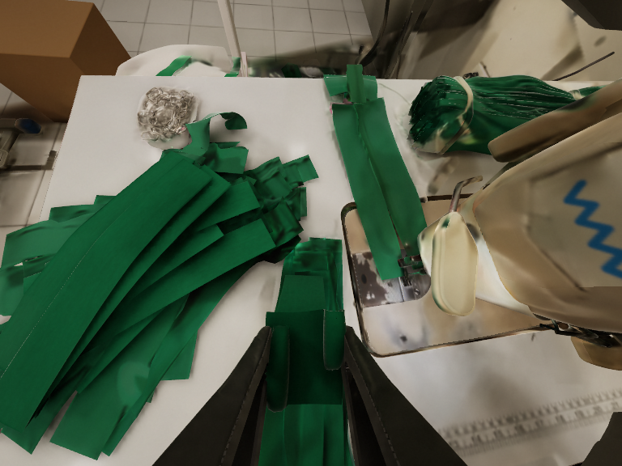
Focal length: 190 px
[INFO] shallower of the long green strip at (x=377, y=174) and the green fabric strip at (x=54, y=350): The green fabric strip.
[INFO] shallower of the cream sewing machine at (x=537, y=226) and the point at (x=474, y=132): The cream sewing machine at (x=537, y=226).
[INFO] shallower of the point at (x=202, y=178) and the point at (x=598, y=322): The point at (x=598, y=322).
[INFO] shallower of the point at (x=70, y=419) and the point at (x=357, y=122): The point at (x=70, y=419).
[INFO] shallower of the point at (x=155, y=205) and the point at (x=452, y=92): The point at (x=155, y=205).
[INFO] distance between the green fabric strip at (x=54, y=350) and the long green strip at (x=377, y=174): 36.3 centimetres.
